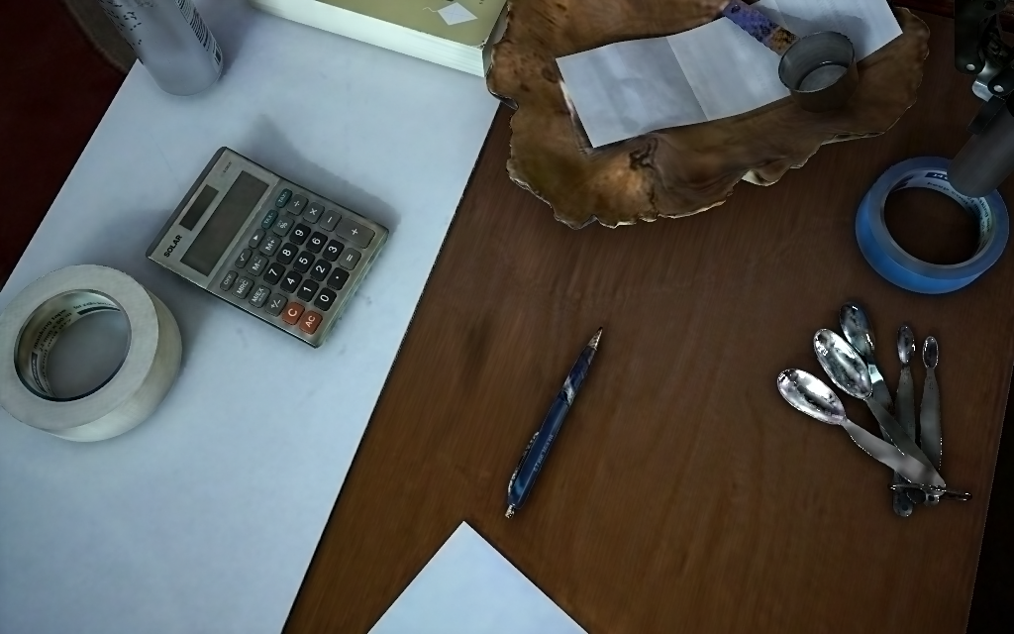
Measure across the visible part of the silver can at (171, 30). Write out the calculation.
Real size ≈ 5.6 cm
Opposite edges: (136, 56), (199, 11)
Size in the image = sqrt((199 - 136)^2 + (56 - 11)^2) = 77 px
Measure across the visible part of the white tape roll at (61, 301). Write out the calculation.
Real size ≈ 12.0 cm
Opposite edges: (91, 264), (91, 441)
Size in the image = 441 - 264 = 177 px
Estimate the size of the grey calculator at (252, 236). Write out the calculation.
Real size ≈ 14.4 cm
Opposite edges: (181, 200), (356, 290)
Size in the image = sqrt((356 - 181)^2 + (290 - 200)^2) = 197 px
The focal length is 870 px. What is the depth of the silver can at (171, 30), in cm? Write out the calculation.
Distance from the camera = focal length * real size / size in the image = 870 * 5.6 / 77 = 63.3 cm
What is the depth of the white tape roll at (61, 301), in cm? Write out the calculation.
Distance from the camera = focal length * real size / size in the image = 870 * 12.0 / 177 = 59.0 cm
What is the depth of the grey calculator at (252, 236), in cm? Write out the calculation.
Distance from the camera = focal length * real size / size in the image = 870 * 14.4 / 197 = 63.6 cm
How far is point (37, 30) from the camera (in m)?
1.215
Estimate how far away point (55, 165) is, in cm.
113.9
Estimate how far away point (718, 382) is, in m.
0.587
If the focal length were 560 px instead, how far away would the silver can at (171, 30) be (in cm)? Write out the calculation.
Distance from the camera = focal length * real size / size in the image = 560 * 5.6 / 77 = 40.7 cm
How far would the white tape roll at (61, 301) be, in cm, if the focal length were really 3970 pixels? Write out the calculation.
Distance from the camera = focal length * real size / size in the image = 3970 * 12.0 / 177 = 269.2 cm
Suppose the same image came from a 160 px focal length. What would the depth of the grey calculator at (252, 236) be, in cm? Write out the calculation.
Distance from the camera = focal length * real size / size in the image = 160 * 14.4 / 197 = 11.7 cm
